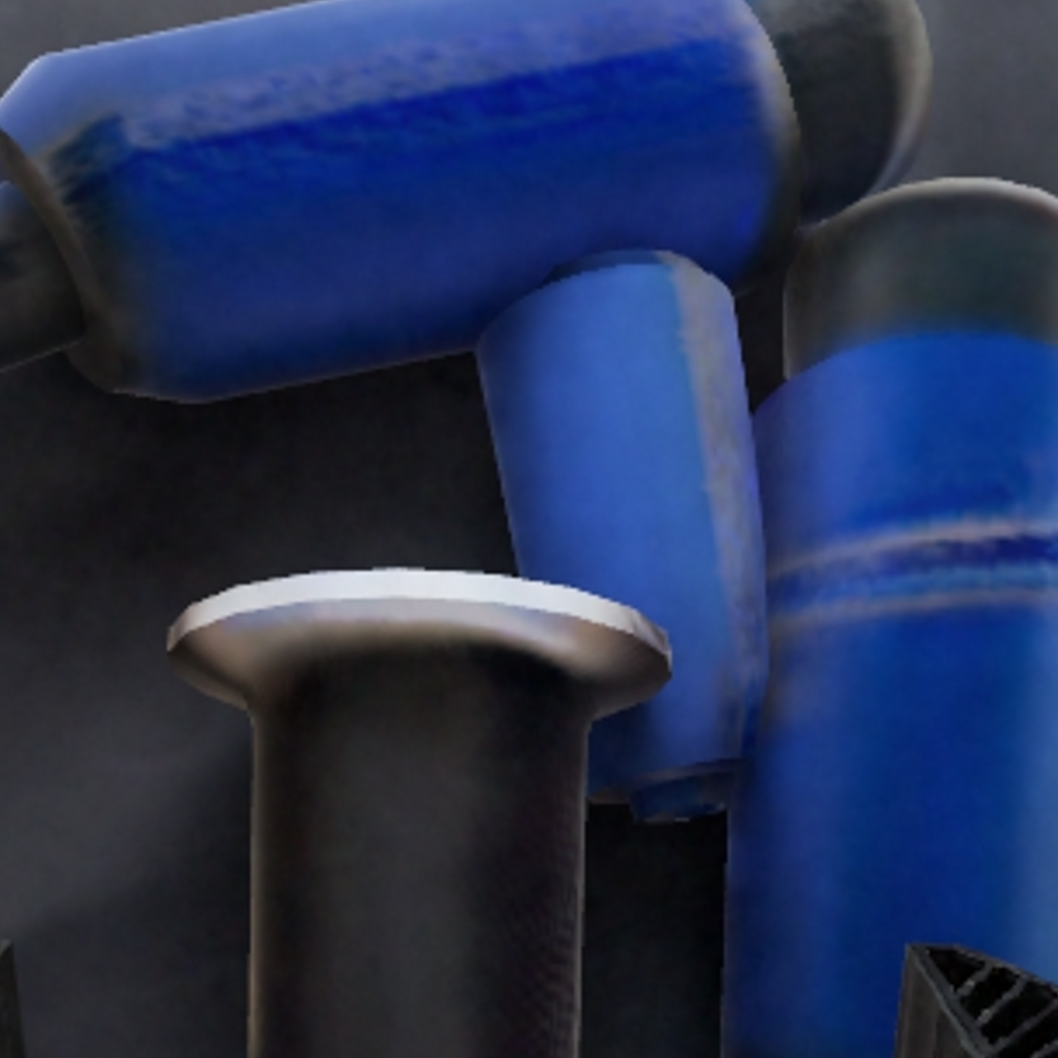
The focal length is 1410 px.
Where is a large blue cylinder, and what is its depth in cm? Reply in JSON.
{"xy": [816, 74], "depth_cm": 29.9}
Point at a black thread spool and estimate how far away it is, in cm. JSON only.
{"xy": [353, 1007], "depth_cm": 19.3}
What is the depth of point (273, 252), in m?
0.249
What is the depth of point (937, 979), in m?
0.150
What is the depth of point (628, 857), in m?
0.272
